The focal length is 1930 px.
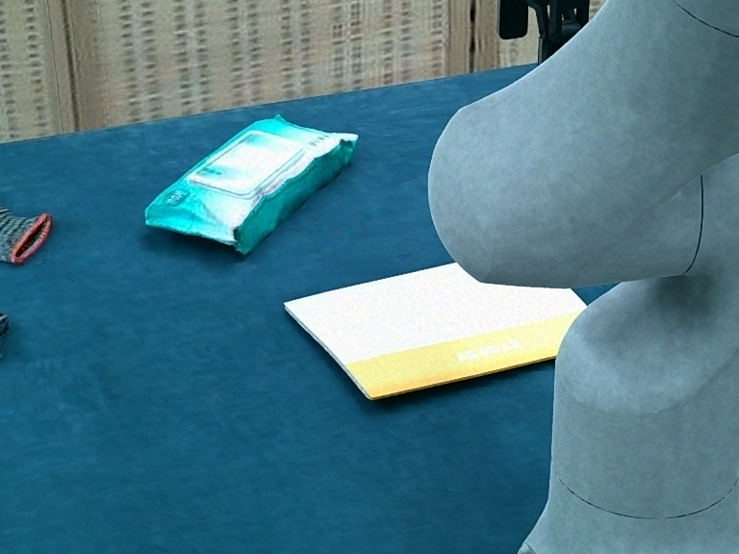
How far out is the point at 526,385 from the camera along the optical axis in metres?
1.467

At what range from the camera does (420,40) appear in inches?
94.10

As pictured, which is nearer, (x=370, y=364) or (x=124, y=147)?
(x=370, y=364)

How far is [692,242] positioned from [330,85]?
1445 mm

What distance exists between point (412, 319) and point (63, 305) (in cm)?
28.6

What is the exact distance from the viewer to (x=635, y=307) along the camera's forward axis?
1.079 meters

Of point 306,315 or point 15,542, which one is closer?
point 15,542

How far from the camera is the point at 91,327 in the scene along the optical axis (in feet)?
5.063

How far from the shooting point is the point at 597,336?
3.536 ft

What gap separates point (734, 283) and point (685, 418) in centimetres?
8.4

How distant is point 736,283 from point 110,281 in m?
0.711

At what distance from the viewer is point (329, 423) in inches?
56.29

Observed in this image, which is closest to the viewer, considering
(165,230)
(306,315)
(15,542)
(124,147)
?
(15,542)

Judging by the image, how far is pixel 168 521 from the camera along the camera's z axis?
133.6 cm

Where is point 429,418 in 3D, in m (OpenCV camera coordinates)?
(0.045, 0.105, 1.433)

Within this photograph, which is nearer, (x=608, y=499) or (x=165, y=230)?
(x=608, y=499)

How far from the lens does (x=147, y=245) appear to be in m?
1.648

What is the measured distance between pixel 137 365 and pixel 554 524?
0.467 m

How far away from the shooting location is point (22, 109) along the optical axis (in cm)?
232.5

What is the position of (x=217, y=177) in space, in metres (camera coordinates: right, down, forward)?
(-0.131, -0.086, 1.668)

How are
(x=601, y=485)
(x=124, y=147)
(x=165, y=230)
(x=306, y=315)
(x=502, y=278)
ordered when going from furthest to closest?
(x=124, y=147) > (x=165, y=230) > (x=306, y=315) > (x=601, y=485) > (x=502, y=278)

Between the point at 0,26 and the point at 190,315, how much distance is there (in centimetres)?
82.5

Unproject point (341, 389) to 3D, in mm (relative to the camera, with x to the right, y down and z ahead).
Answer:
(-22, 85, 1467)
